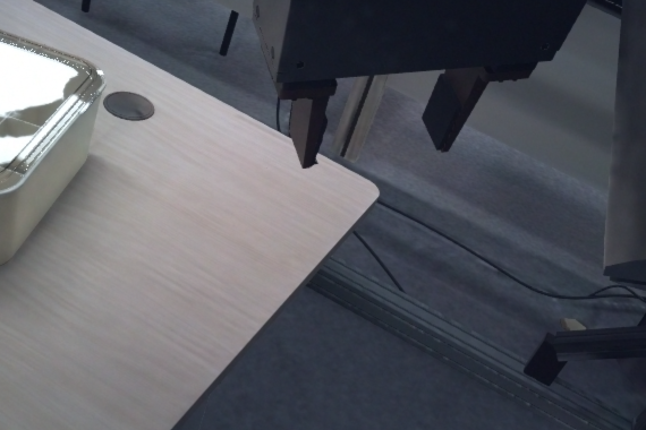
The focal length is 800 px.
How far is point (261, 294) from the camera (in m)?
0.643
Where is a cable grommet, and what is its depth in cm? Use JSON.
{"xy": [132, 103], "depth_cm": 79.3}
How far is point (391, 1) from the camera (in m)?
0.331
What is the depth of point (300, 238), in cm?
71.2
